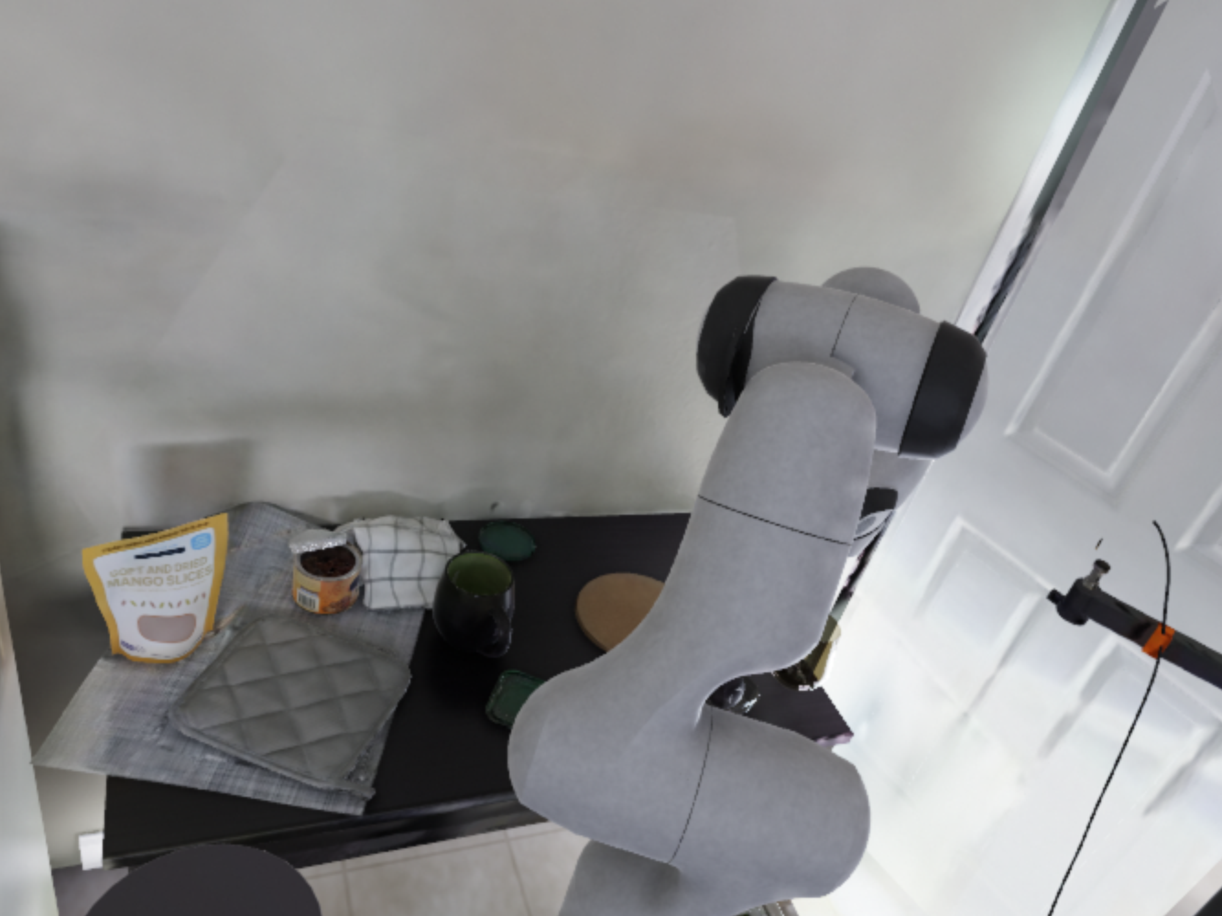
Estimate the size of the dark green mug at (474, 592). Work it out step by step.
Actual span ≈ 13.1 cm
Edges: (468, 651), (479, 551)
Span in the image = √((479 - 468)² + (651 - 551)²) = 101 px
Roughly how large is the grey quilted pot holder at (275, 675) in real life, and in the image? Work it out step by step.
Actual span ≈ 21.8 cm
Edges: (207, 666), (381, 729)
Span in the image = √((381 - 207)² + (729 - 666)²) = 185 px
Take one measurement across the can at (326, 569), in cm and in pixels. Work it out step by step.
Actual span ≈ 11.3 cm
Edges: (323, 529), (330, 615)
Span in the image = √((330 - 323)² + (615 - 529)²) = 86 px
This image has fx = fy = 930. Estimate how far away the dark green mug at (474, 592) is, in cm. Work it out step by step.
Distance = focal length · actual span / span in the image = 930 · 13.1 / 101 = 120.6 cm
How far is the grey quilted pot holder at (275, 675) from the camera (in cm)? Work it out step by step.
Distance = focal length · actual span / span in the image = 930 · 21.8 / 185 = 109.6 cm
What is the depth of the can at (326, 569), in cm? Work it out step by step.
Distance = focal length · actual span / span in the image = 930 · 11.3 / 86 = 122.2 cm
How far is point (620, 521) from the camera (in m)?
1.55
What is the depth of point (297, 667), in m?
1.12
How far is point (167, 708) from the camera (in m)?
1.04
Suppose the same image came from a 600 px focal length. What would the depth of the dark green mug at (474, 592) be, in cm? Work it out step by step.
Distance = focal length · actual span / span in the image = 600 · 13.1 / 101 = 77.8 cm
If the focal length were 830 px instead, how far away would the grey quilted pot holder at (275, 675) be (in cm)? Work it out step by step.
Distance = focal length · actual span / span in the image = 830 · 21.8 / 185 = 97.8 cm
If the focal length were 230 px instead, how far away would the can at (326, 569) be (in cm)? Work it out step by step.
Distance = focal length · actual span / span in the image = 230 · 11.3 / 86 = 30.2 cm
